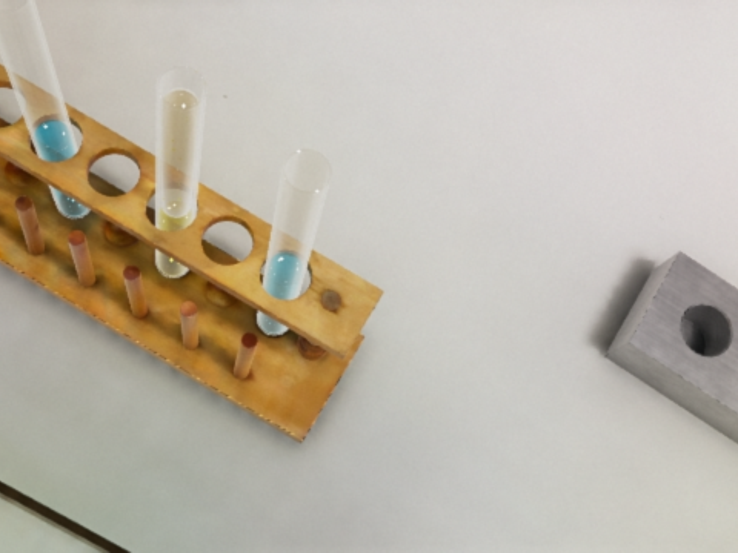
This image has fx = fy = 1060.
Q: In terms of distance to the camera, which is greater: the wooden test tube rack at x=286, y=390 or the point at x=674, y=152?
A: point at x=674, y=152
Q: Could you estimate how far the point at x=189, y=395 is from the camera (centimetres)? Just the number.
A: 52.9
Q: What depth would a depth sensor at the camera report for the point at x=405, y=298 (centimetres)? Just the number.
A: 55.9
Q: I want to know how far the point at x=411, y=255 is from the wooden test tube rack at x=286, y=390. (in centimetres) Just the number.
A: 10.2
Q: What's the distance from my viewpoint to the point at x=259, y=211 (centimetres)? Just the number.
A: 56.1
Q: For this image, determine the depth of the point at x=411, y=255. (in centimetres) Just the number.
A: 56.7
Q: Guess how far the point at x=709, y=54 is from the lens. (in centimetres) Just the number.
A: 63.1
